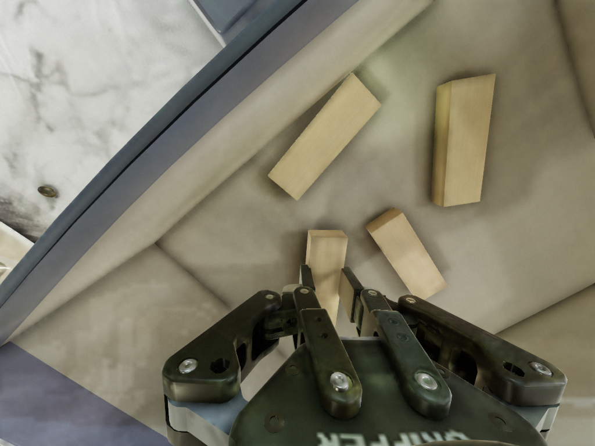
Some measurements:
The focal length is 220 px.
The estimated distance from the wooden block @ (302, 171) to pixel (257, 375) is 6 inches.
Pixel (36, 119) sits 6 inches from the camera.
The wooden block @ (302, 171) sits 6 inches from the camera.
